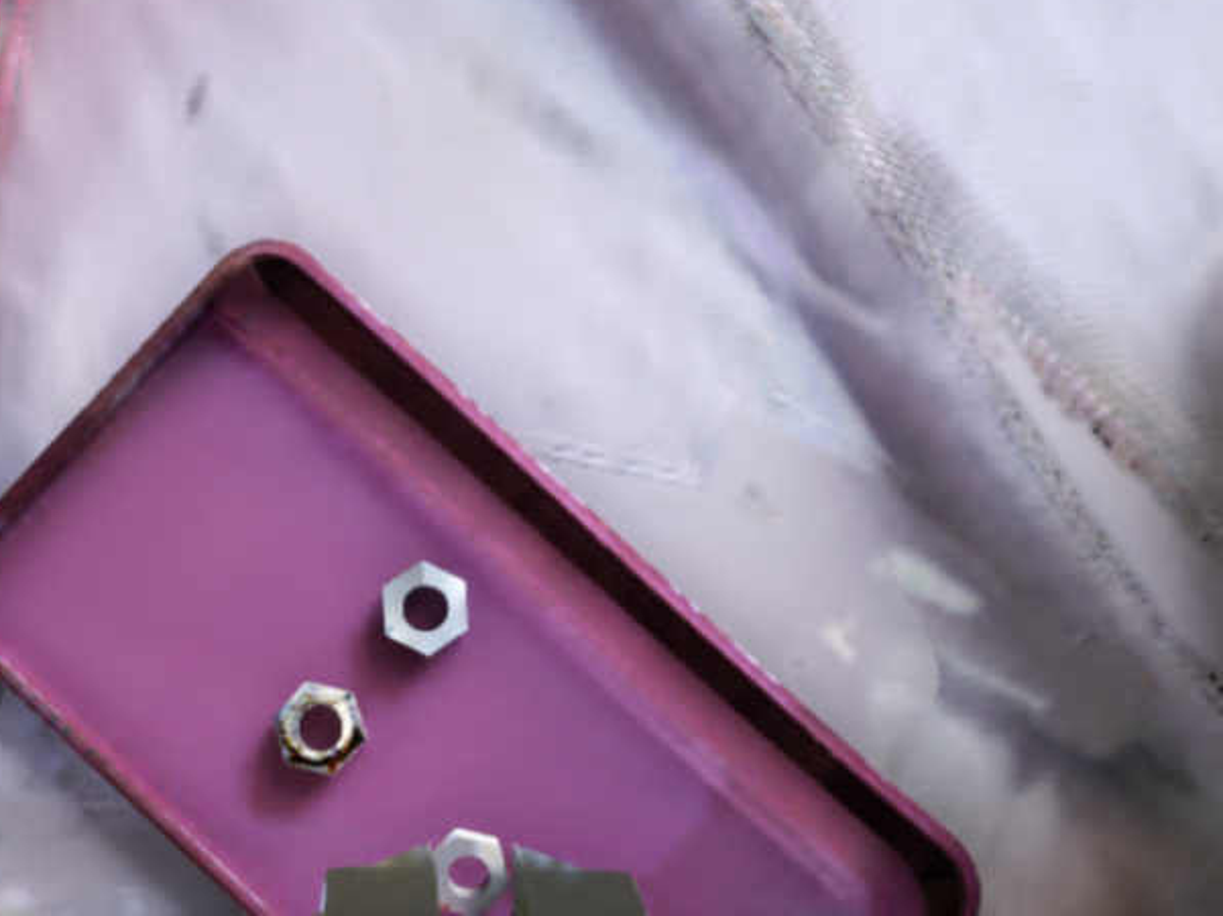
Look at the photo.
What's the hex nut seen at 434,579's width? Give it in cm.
1.4 cm.

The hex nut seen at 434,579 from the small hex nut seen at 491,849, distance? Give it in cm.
5.3 cm.

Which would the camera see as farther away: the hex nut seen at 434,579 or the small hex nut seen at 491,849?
The hex nut.

